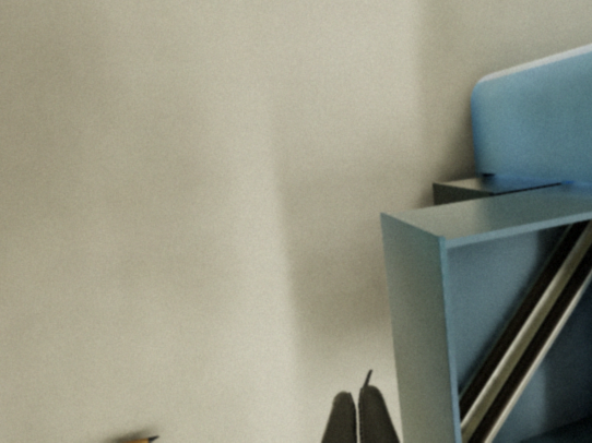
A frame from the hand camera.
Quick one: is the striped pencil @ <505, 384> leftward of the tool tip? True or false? False.
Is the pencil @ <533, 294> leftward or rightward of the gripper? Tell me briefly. Right!
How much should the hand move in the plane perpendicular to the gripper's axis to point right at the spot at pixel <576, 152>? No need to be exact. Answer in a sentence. The move is 3in right and 2in up.
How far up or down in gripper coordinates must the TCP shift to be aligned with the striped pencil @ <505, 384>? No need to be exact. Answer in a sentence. In gripper coordinates, the vertical correction needed to align with the striped pencil @ <505, 384> is 1in down.
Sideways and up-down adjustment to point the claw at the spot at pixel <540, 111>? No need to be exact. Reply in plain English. 3in right and 2in up to line up with the spot at pixel <540, 111>.
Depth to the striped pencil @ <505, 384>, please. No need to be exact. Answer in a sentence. It's 5in away.
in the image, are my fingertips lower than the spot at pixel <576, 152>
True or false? True.
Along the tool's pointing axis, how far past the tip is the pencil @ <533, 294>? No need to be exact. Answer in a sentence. The pencil @ <533, 294> is 2in ahead.
